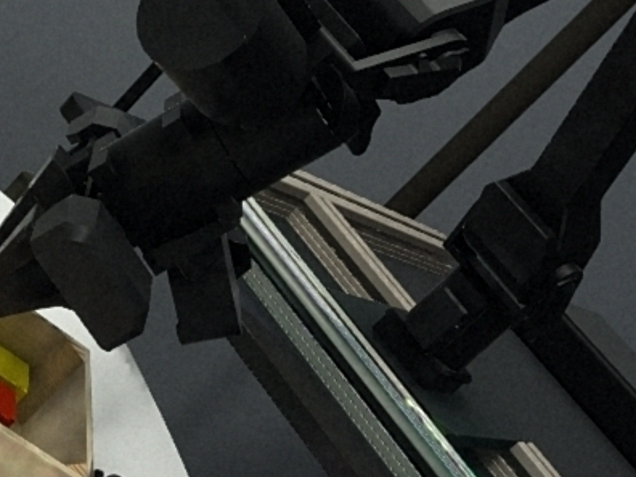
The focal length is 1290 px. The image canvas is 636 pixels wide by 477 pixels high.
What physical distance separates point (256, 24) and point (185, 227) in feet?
0.432

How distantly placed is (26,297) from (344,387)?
1.074 ft

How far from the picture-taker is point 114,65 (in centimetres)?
201.9

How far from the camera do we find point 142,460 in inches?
32.24

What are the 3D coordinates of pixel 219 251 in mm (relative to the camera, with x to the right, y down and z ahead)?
(-48, 6, 620)

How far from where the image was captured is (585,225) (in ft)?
2.864

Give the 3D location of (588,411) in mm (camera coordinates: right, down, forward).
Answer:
(303, 197, 1499)

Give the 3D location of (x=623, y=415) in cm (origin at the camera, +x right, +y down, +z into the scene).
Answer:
(33.8, 19.7, 148.1)

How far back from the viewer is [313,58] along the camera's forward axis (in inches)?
22.35

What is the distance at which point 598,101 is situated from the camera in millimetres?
823

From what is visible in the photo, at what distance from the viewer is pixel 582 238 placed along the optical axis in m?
0.874

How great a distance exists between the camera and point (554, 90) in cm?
216.0

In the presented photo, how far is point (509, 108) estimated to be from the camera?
138.7 centimetres

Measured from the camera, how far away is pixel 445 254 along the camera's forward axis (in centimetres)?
144.6
